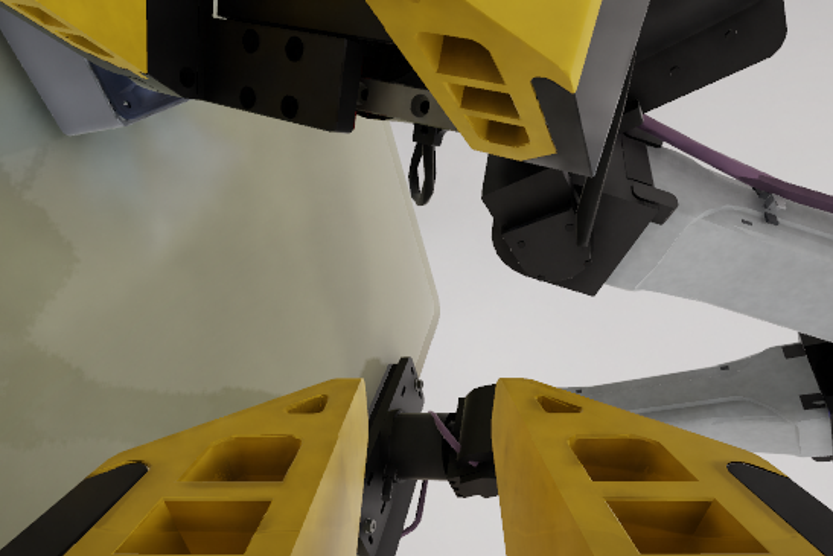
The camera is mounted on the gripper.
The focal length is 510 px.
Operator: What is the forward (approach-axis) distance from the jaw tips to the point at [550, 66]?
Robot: 1.0 centimetres
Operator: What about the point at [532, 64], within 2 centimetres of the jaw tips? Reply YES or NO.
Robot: NO
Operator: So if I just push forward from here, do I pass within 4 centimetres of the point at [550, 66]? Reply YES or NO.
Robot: NO
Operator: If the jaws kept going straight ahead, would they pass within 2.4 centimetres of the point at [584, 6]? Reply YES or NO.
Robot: NO
